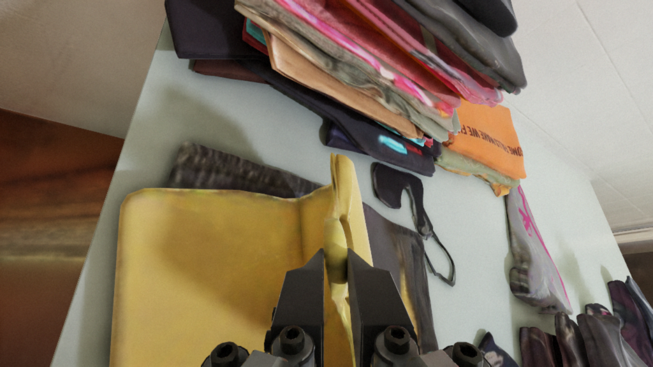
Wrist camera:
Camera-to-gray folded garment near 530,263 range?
Approx. 48.9cm.
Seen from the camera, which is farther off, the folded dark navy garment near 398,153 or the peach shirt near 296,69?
The folded dark navy garment.
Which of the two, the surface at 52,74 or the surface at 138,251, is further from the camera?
The surface at 52,74.
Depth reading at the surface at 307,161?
Approx. 30.5cm.
